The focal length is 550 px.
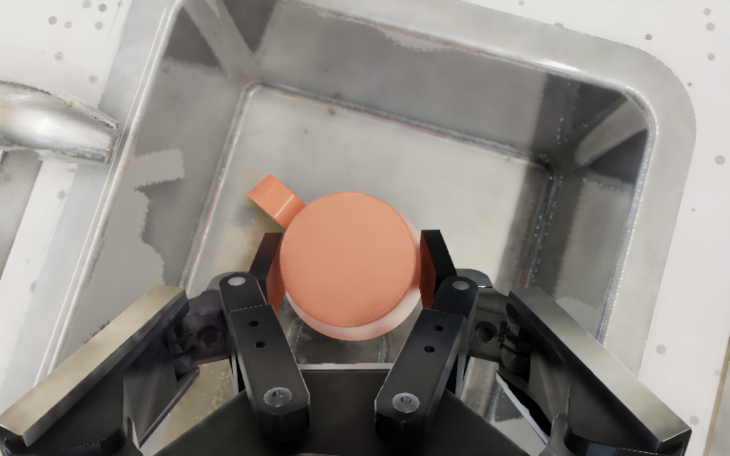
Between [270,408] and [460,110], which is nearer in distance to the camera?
[270,408]

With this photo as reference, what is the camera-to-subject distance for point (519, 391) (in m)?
0.16

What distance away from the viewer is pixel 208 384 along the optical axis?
23.6cm

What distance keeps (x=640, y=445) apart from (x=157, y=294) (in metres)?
0.12

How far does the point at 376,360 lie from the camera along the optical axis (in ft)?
0.78

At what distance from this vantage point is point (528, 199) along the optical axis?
241 millimetres

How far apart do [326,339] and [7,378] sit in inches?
4.60

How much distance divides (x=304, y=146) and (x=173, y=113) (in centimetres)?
6.5

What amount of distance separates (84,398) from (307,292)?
7.5cm

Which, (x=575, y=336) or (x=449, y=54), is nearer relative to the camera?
(x=575, y=336)

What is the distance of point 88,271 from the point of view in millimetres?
172

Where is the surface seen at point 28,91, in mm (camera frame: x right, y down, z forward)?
(-88, -36, 143)

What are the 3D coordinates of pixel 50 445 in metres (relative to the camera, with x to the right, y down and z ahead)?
(-0.061, 0.042, 0.107)

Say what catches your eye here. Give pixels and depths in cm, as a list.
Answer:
- cup (324, 261): 18.0 cm

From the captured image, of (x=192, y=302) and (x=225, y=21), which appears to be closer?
(x=192, y=302)

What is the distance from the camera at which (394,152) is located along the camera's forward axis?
0.802 ft

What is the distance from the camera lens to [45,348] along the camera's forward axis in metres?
0.17

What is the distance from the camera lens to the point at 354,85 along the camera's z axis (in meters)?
0.23
